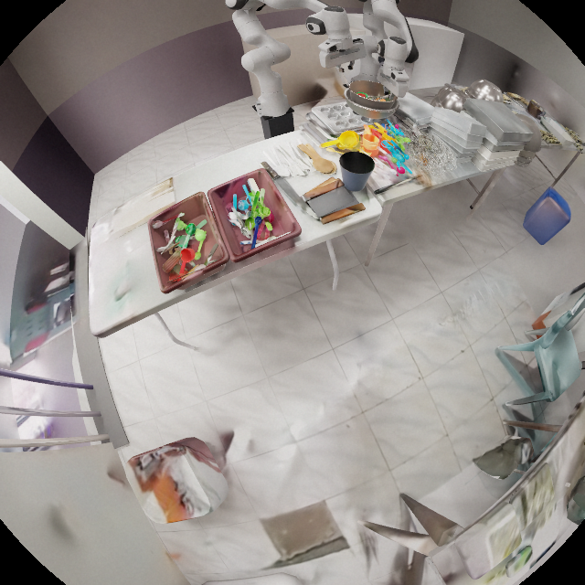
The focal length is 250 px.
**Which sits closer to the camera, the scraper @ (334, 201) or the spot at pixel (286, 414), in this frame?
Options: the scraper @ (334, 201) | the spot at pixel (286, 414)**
the scraper @ (334, 201)

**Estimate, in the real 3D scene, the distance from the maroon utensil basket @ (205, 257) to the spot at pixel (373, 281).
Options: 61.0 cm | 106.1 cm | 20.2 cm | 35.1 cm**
106.1 cm

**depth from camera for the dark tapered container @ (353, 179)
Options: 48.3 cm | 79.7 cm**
79.7 cm

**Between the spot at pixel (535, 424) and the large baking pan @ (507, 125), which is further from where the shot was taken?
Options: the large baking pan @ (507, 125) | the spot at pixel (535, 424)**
the spot at pixel (535, 424)

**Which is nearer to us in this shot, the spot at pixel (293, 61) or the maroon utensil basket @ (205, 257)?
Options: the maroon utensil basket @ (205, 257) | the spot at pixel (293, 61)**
the maroon utensil basket @ (205, 257)

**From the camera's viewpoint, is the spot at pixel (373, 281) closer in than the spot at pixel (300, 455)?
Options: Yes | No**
No

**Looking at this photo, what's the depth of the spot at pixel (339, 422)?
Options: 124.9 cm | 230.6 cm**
124.9 cm

